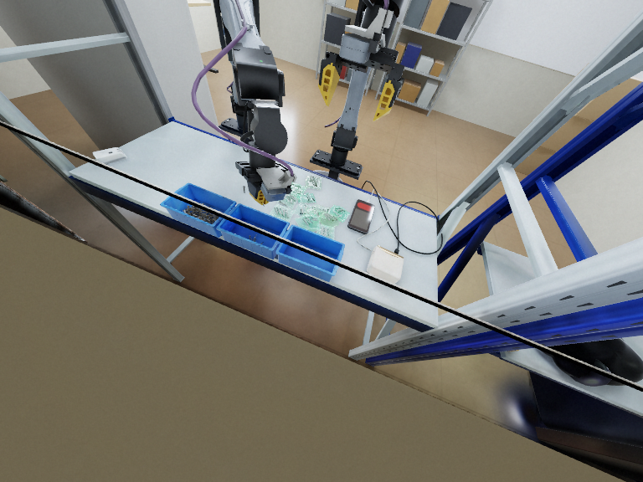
Looking through the camera, the point at <434, 387> is about 43.5 inches away.
From the viewpoint of this photo, the point at <136, 261> is 48.3 inches away.
From the viewpoint of this photo, the point at <569, 397> is 39.9 inches away.
The actual distance between the point at <295, 285> and the point at <290, 334> is close to 11.8 inches.
Taking depth into account, the point at <15, 36> and the point at <569, 397> are 141.1 inches apart.
Judging by eye, the point at <277, 289> is 50.1 inches from the camera.
The point at <290, 334> has a depth from the camera of 44.7 inches.
The point at <15, 36> has a depth from the camera of 42.5 inches.
